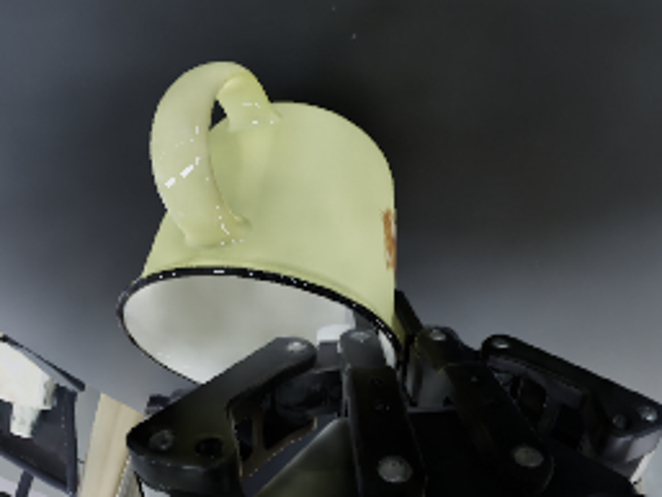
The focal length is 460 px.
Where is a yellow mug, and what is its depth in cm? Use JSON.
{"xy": [318, 225], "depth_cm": 12.8}
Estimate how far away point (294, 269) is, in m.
0.118
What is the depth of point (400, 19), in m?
0.138
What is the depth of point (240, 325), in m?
0.199
